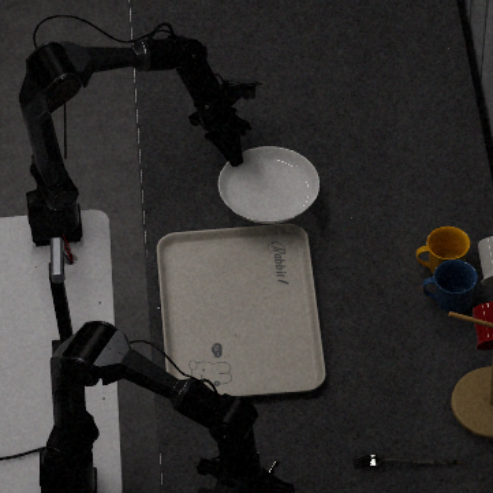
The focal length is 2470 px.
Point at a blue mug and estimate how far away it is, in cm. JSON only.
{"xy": [456, 284], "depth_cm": 436.4}
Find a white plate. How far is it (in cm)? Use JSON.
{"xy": [271, 176], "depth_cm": 449.2}
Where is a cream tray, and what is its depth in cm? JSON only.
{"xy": [257, 322], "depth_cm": 434.7}
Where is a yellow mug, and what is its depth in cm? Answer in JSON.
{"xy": [458, 239], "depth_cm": 437.6}
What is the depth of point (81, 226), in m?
4.615
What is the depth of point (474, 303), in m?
4.344
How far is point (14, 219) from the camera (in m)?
4.670
